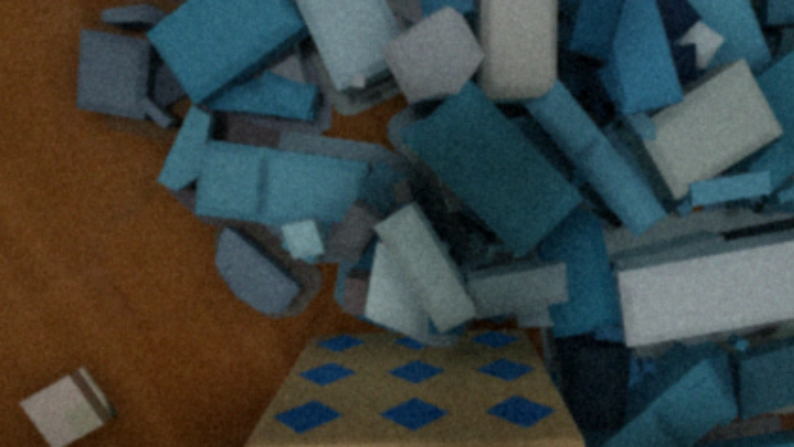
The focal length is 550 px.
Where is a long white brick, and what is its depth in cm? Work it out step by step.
Position in the image: (787, 266)
Endpoints: (748, 237), (763, 322)
Size in the image = √((763 − 748)² + (322 − 237)²) = 86 px
Real size ≈ 1.9 cm
Distance = focal length × real size ÷ size in the image = 550 × 1.9 ÷ 86 = 12.2 cm
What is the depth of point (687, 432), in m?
0.13
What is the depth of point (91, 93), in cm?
12.3
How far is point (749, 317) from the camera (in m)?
0.12
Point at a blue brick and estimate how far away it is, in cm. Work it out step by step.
Position in the image: (455, 129)
Endpoints: (437, 109), (553, 228)
Size in the image = √((553 − 437)² + (228 − 109)²) = 166 px
Real size ≈ 3.3 cm
Distance = focal length × real size ÷ size in the image = 550 × 3.3 ÷ 166 = 10.9 cm
